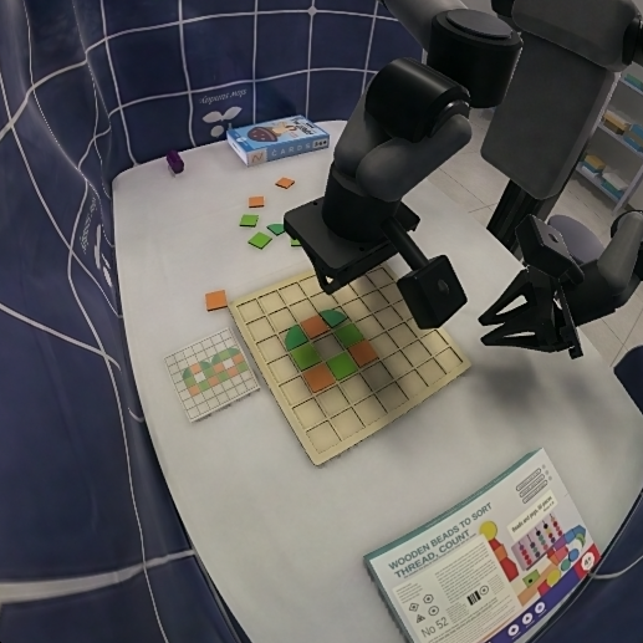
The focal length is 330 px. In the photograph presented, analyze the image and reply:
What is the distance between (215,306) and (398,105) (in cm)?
31.9

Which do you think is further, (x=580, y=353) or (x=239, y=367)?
(x=239, y=367)

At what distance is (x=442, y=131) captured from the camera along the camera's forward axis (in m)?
0.169

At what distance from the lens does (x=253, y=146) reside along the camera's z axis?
58.3 cm

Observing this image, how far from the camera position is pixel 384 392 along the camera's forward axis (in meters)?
0.354

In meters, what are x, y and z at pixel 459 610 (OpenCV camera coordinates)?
(0.115, 0.262, 0.202)

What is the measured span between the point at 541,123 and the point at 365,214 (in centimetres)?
45.0

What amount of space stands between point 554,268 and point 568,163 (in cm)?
39.1

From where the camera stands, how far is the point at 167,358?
1.195ft

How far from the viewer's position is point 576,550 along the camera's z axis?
22.0 centimetres

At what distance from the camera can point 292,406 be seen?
339 mm

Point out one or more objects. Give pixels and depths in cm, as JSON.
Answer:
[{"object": "pattern card", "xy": [205, 388], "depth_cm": 34.9}, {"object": "blue card game box", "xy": [311, 147], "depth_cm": 63.3}, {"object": "wooden grid board", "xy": [319, 424], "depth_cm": 33.0}, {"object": "colorful game box", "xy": [496, 567], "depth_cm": 22.3}]

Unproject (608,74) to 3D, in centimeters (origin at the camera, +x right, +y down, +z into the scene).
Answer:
(42.6, -36.9, 26.2)

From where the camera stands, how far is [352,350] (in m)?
0.375

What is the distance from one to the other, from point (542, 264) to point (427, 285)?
99 millimetres

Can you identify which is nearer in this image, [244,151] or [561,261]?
[561,261]

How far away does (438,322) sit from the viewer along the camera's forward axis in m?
0.219

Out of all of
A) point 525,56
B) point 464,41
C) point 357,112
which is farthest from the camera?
point 525,56
